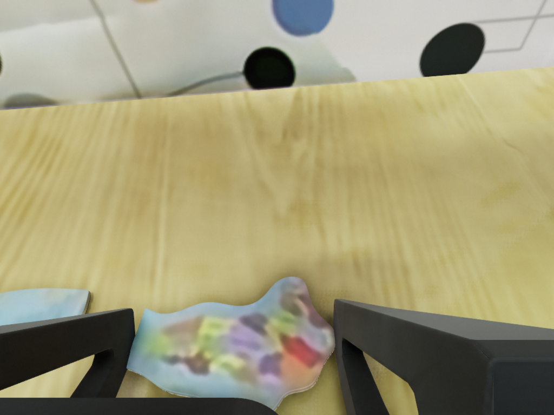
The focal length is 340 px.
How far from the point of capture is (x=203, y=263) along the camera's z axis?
0.480 ft

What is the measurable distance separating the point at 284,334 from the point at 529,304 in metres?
0.10

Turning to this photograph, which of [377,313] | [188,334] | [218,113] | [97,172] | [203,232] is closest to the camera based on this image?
[377,313]

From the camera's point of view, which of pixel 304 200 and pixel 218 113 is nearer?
pixel 304 200

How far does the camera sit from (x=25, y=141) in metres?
0.20

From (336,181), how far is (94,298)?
119 mm

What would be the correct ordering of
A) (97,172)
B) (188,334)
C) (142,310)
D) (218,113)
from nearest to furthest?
(188,334), (142,310), (97,172), (218,113)

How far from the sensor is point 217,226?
157 mm

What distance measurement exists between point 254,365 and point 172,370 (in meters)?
0.03

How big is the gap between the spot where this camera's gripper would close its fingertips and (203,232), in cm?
5.4

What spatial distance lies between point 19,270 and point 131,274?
0.162 ft

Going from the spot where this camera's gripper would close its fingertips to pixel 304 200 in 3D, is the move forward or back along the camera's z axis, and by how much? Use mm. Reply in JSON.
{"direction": "forward", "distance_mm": 52}

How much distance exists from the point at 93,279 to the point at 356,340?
0.11 m

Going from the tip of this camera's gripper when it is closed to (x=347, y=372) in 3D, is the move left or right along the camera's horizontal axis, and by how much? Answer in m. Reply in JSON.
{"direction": "right", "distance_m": 0.033}

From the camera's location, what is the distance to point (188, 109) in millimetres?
210

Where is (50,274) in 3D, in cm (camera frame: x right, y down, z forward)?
(-9.6, 2.8, 14.6)

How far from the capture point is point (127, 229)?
158mm

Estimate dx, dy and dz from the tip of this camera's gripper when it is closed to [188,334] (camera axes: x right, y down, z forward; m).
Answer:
(-0.015, 0.003, -0.001)

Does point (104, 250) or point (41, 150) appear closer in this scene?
point (104, 250)

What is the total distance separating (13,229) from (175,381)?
0.12 m

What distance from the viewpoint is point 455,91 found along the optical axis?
212 millimetres

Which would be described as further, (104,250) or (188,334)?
(104,250)

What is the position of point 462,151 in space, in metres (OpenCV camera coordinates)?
(0.098, -0.030, 0.181)

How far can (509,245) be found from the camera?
0.482 feet

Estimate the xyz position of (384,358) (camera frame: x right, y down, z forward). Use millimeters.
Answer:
(20, 28, 64)

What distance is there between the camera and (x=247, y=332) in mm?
112

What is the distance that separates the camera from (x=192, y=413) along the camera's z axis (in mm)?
32
